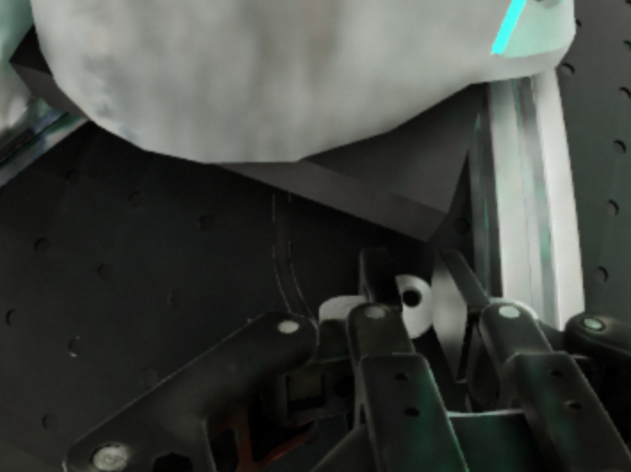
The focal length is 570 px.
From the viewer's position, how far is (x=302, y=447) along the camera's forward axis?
0.518ft

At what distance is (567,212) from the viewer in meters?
0.15

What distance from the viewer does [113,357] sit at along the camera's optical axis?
16.5 centimetres

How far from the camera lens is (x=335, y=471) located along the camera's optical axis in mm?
79

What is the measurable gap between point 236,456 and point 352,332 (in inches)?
1.32

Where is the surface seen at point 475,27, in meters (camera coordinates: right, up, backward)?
(0.035, 0.047, -0.120)

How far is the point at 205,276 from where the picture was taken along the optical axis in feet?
0.56

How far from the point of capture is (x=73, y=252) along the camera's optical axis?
174mm

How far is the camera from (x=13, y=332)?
0.17 metres

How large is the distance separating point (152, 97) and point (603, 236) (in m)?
0.15

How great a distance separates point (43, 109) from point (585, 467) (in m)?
0.17

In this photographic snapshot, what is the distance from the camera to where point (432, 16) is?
0.11 m

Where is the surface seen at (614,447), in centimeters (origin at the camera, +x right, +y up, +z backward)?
(4.3, -3.1, -7.2)

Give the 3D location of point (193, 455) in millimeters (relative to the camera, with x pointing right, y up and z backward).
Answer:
(-18, -31, -77)

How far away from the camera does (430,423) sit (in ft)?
0.26

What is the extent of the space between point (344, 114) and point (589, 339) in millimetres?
73
